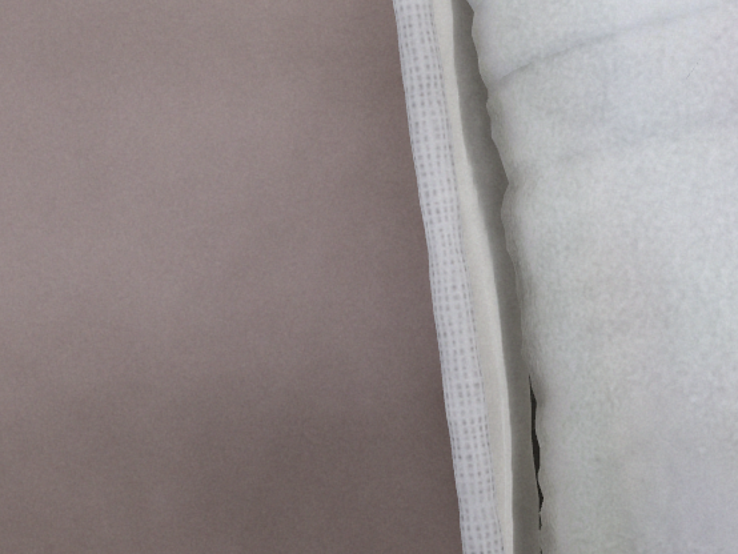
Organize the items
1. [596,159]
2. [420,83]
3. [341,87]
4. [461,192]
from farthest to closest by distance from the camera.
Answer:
[341,87], [596,159], [461,192], [420,83]

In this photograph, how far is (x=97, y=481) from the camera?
0.337m

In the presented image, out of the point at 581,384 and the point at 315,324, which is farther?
the point at 315,324

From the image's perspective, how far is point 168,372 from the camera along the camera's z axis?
33.5cm

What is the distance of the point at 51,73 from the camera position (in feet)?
1.103

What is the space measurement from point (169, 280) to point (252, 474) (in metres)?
0.058

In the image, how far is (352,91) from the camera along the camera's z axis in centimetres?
32.9

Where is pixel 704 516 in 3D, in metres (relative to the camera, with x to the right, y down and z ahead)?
(0.064, 0.046, 0.234)

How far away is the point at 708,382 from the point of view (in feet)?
0.764

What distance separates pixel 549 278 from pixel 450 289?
7.0cm

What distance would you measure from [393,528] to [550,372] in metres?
0.095

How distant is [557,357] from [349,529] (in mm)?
105

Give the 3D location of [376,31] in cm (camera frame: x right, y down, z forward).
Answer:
(0.2, -6.6, 32.8)

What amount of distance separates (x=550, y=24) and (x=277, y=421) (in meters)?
0.140

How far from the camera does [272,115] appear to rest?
331 mm

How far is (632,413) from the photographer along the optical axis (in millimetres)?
238

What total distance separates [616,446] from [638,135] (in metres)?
0.061

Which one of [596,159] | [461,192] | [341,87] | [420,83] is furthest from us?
[341,87]

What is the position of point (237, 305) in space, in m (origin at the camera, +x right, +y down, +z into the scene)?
(-0.036, 0.008, 0.333)

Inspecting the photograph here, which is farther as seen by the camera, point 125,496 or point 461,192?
point 125,496

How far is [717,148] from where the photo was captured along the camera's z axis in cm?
23.2

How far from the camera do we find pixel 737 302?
0.232 metres

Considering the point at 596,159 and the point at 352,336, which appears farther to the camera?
the point at 352,336
